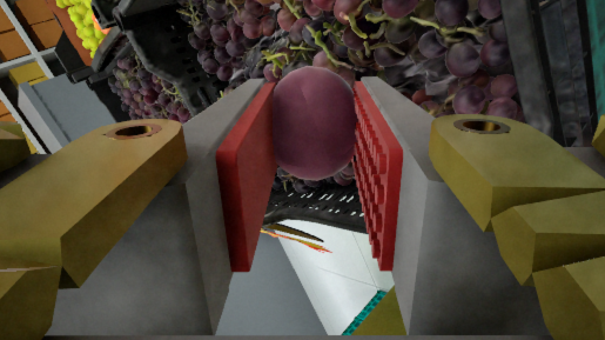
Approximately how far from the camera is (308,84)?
0.09 m

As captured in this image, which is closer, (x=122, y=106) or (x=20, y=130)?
(x=20, y=130)

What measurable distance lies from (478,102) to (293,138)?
0.26m

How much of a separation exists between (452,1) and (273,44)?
267 mm

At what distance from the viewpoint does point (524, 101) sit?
243 mm

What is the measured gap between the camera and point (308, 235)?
0.60 metres

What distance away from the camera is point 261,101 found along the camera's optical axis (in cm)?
8.1

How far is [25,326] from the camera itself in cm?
1.9

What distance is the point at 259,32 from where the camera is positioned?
1.587 feet

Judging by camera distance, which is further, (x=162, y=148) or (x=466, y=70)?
(x=466, y=70)

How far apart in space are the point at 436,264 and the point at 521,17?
0.23 metres

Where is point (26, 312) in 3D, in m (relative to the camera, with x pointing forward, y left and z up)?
(0.020, 0.015, -0.008)

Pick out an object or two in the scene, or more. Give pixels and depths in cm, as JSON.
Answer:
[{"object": "loose grape", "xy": [311, 93], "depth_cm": 8.7}]

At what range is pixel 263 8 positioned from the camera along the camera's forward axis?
0.47 metres

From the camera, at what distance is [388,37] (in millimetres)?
321

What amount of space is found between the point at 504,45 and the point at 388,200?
298 millimetres

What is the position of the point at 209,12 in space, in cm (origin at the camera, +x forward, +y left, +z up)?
(50.2, 12.2, 20.8)

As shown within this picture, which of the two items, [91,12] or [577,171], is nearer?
[577,171]
